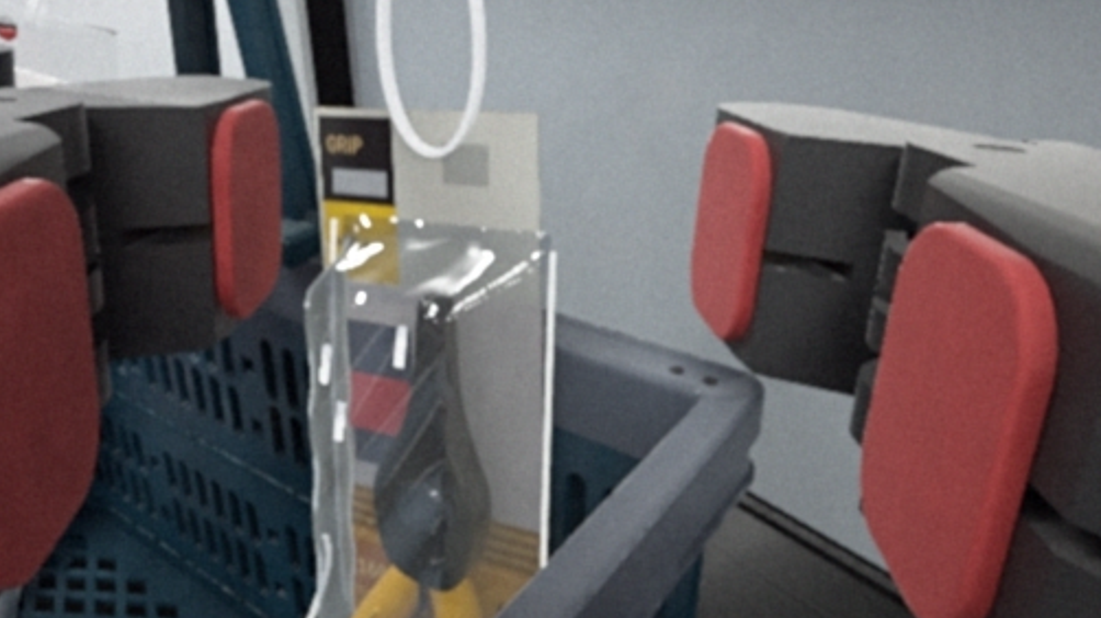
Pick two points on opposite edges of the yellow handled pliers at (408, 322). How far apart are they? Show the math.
Actual size: about 4.7 cm
Endpoints: (305, 320), (552, 325)
Size in the image = sqrt((552 - 305)^2 + (325 - 320)^2) = 247 px
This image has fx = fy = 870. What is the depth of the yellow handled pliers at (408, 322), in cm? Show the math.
Distance = focal length * actual size / size in the image = 870 * 4.7 / 247 = 16.6 cm
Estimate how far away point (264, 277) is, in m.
0.153
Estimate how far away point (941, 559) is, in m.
0.075
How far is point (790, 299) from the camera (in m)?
0.132
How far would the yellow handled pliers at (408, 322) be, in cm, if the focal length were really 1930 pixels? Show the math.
Distance = focal length * actual size / size in the image = 1930 * 4.7 / 247 = 36.7 cm
